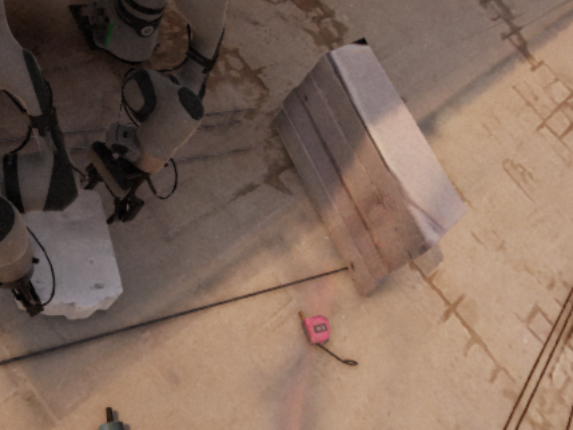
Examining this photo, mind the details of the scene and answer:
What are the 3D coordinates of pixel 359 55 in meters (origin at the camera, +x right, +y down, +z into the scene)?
(0.209, -0.453, 1.706)

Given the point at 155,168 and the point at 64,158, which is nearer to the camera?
the point at 64,158

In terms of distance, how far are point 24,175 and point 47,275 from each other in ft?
1.034

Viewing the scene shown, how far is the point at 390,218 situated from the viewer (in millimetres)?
1537

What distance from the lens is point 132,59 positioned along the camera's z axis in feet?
5.438

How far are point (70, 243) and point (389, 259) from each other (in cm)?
77.7

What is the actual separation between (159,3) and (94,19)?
0.797ft

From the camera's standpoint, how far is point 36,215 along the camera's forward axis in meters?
1.244

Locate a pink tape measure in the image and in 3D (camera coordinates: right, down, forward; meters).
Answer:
(314, 329), at (0.070, 0.283, 1.501)

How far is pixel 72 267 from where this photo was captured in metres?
1.224

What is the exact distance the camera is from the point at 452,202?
1.565 metres

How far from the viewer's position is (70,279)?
120.8 centimetres

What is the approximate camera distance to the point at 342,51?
1.676 metres

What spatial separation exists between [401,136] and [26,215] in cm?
93.5

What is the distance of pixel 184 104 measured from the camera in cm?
116.2

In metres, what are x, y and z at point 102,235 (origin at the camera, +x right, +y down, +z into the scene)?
(-0.392, 0.044, 1.294)

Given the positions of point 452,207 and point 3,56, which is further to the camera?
point 452,207

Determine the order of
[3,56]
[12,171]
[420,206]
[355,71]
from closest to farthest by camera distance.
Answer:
[3,56] < [12,171] < [420,206] < [355,71]
